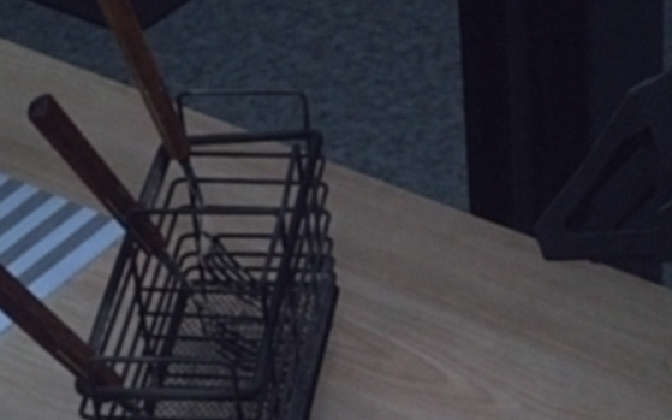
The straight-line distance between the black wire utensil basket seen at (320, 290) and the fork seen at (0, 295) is 0.7 feet.
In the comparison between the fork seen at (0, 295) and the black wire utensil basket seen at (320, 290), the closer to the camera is the fork.
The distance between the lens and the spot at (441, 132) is 8.0 feet.
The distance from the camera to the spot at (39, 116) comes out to 3.5 feet.
